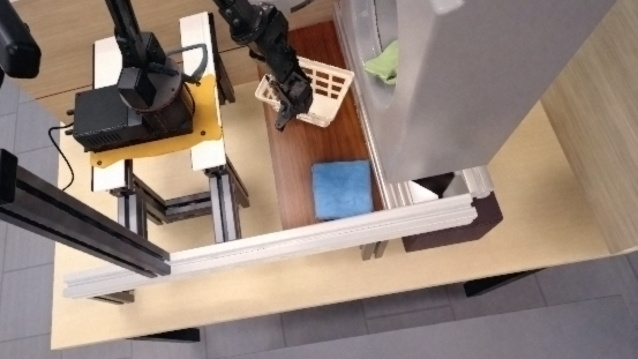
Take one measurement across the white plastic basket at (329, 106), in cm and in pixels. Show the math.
Physical span ≈ 10.0 cm
Opposite edges: (309, 122), (326, 64)
Span in pixels = √((326 - 309)² + (122 - 64)²) = 60 px
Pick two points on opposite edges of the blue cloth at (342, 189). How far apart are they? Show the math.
Physical span ≈ 9.7 cm
Opposite edges: (313, 192), (371, 187)
Span in pixels = √((371 - 313)² + (192 - 187)²) = 58 px
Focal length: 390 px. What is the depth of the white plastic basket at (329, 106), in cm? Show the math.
Distance = focal length · physical span / span in pixels = 390 · 10.0 / 60 = 65.0 cm
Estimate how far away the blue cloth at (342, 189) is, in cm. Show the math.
Distance = focal length · physical span / span in pixels = 390 · 9.7 / 58 = 65.2 cm
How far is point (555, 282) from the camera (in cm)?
136.0
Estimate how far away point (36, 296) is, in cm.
169.5
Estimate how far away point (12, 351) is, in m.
1.63
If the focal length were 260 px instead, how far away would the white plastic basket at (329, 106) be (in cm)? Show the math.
Distance = focal length · physical span / span in pixels = 260 · 10.0 / 60 = 43.3 cm
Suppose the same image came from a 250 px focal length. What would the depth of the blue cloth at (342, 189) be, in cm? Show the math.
Distance = focal length · physical span / span in pixels = 250 · 9.7 / 58 = 41.8 cm
